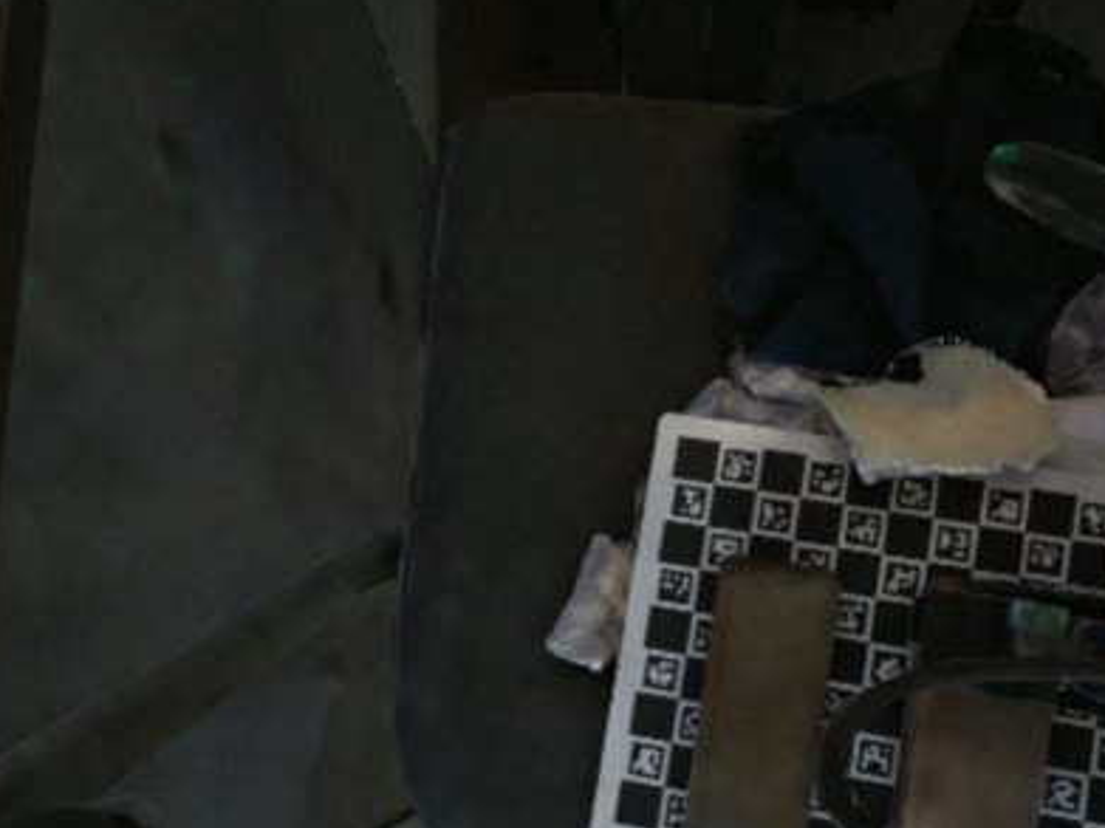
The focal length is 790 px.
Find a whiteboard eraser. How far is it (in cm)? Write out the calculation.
Position in the image: (787, 628)
Endpoints: (701, 704), (822, 722)
Span in pixels = sqrt((822 - 701)**2 + (722 - 704)**2) = 122 px
Actual span ~ 5.0 cm
Distance from the camera = focal length * actual span / span in pixels = 790 * 5.0 / 122 = 32.4 cm
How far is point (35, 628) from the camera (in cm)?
36.9
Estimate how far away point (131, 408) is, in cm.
45.0
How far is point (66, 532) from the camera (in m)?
0.393
